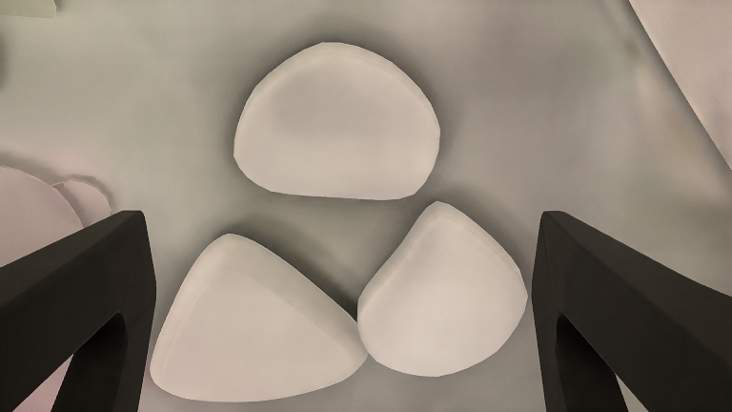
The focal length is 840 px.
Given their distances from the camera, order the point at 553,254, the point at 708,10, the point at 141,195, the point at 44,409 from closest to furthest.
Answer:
the point at 553,254, the point at 708,10, the point at 141,195, the point at 44,409

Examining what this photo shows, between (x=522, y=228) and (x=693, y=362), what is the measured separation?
0.309ft

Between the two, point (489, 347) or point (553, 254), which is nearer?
point (553, 254)

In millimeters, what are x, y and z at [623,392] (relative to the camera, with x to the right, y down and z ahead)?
(56, 40, 182)

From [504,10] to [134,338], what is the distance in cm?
7.6

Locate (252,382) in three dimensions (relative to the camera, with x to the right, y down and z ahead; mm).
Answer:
(-22, 35, 164)

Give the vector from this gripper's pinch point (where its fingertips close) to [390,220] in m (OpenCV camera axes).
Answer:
(0.008, -0.003, 0.042)

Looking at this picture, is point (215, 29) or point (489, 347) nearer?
point (215, 29)

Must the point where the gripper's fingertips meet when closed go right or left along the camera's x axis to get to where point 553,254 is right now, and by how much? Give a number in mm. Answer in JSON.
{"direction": "right", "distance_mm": 26}

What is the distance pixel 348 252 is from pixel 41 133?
59mm

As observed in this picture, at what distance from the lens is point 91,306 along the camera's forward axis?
0.295ft

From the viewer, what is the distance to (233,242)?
15.1cm

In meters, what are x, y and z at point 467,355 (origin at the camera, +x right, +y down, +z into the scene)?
(0.020, 0.029, 0.163)

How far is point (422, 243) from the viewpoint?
148 millimetres

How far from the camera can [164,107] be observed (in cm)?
14.2

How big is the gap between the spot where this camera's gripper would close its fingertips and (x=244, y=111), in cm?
3.4

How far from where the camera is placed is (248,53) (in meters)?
0.137

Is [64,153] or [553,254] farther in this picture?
[64,153]

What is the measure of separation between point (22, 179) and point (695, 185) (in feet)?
0.394

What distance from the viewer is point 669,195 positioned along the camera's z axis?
15.3 cm

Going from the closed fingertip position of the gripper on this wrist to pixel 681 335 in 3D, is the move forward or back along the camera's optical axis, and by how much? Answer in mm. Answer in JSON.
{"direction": "back", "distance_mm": 49}

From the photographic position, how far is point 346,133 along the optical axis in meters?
0.135

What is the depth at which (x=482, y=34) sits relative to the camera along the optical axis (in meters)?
0.136

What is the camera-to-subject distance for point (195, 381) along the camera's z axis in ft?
0.537

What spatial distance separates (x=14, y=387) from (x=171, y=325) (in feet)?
0.277

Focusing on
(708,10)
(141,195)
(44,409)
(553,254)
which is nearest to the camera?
(553,254)
